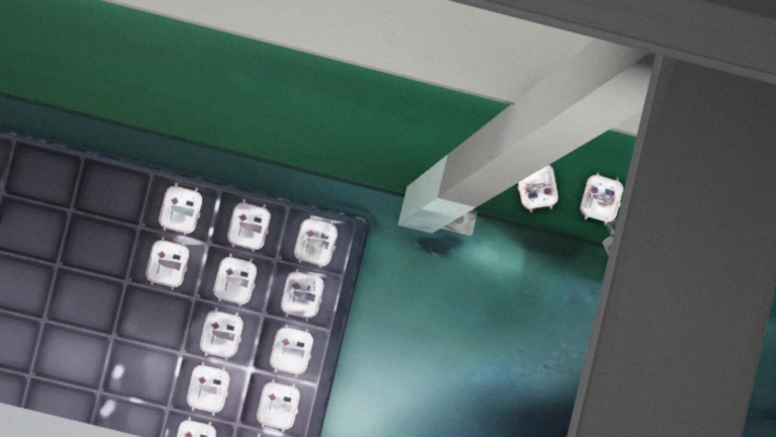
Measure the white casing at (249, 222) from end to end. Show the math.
Physical size ≈ 4.7 cm
Edge pixels: (244, 247), (254, 205)
Size in pixels = sqrt((254 - 244)^2 + (247 - 205)^2) = 43 px
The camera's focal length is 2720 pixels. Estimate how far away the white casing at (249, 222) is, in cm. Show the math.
Distance = focal length * physical size / size in pixels = 2720 * 4.7 / 43 = 297.3 cm
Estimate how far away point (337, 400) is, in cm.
286.9
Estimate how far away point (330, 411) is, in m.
2.867
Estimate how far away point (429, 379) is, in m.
2.881
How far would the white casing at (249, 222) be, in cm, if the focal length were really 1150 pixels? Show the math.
Distance = focal length * physical size / size in pixels = 1150 * 4.7 / 43 = 125.7 cm
